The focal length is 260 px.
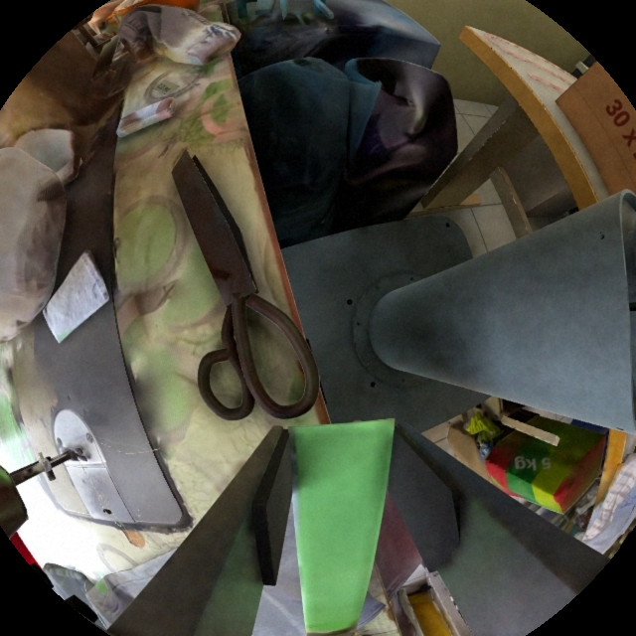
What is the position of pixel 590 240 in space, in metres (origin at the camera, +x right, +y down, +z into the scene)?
(0.148, -0.042, 0.082)

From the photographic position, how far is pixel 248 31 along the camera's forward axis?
22.8cm

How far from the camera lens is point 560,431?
0.47 m

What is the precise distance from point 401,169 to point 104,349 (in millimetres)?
517

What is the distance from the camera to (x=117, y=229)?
0.14 meters

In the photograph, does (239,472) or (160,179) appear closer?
(239,472)

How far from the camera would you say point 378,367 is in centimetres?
54.4

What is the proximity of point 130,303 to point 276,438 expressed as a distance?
0.12 metres

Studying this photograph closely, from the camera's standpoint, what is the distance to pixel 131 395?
0.421ft

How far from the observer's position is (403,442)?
0.08 m

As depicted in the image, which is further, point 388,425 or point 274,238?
point 274,238

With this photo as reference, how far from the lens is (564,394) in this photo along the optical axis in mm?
107

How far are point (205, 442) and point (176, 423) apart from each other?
0.067 ft

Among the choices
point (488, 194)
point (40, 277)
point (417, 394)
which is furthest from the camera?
point (488, 194)

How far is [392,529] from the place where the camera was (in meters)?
0.14

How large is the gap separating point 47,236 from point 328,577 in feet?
0.91

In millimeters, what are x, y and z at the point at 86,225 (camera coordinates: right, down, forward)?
(-173, -70, 133)
